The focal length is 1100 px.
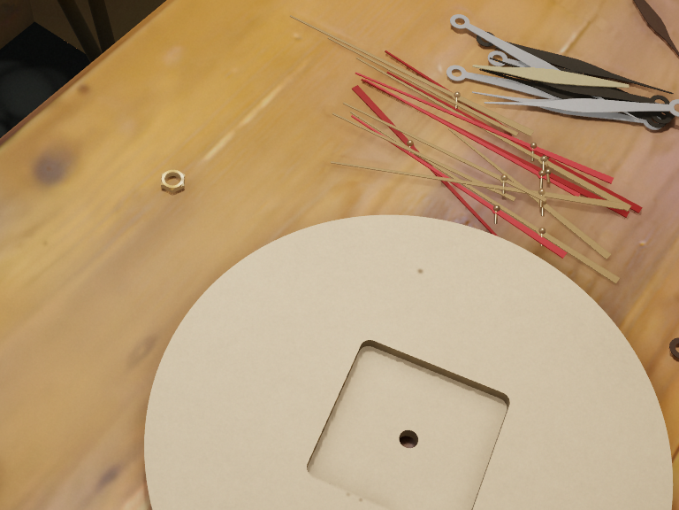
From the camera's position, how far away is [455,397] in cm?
44.9

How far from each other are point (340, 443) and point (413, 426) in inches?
1.19

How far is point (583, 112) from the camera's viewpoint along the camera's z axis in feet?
1.77

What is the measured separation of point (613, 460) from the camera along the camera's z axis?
435mm

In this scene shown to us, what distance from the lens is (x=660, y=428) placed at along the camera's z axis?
44.4cm

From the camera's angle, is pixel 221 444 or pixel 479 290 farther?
pixel 479 290

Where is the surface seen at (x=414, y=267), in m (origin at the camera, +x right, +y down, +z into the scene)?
(0.032, 0.006, 0.474)

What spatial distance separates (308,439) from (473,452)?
2.61 inches

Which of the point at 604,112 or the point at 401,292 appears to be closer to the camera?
the point at 401,292

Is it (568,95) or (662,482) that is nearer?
(662,482)

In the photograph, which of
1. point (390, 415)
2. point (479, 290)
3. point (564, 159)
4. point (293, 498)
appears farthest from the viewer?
point (564, 159)

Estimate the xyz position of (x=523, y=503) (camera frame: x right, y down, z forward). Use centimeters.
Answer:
(7.0, 9.5, 42.2)

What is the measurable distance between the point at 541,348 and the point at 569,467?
5.2cm

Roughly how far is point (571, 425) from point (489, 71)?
0.19 meters

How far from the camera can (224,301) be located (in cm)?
45.7

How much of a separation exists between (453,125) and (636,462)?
18.4 cm

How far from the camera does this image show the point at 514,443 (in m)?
0.43

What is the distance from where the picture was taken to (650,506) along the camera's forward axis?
0.43m

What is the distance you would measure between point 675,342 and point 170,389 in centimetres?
21.7

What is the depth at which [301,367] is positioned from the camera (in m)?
0.44

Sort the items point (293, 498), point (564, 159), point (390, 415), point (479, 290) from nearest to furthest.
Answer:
point (293, 498)
point (390, 415)
point (479, 290)
point (564, 159)

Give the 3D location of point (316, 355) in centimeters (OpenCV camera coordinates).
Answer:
(-0.9, 4.1, 44.8)

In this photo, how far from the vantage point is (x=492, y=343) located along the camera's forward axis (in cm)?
45.8
